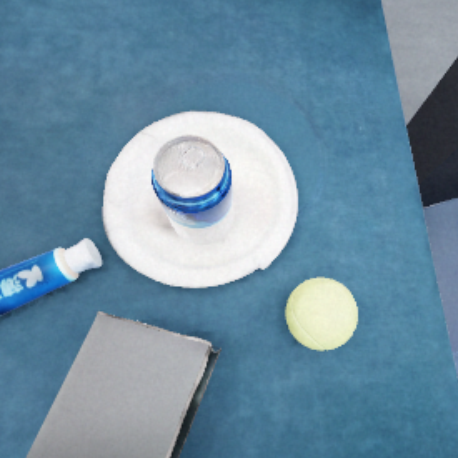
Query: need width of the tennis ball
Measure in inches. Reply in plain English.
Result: The real width of the tennis ball is roughly 2.5 in.
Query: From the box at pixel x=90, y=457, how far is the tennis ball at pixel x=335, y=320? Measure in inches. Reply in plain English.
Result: A string stretched from the box at pixel x=90, y=457 to the tennis ball at pixel x=335, y=320 would measure 7.8 in.
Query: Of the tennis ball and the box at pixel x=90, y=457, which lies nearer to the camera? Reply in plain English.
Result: Out of the tennis ball and the box at pixel x=90, y=457, closest to the camera is the box.
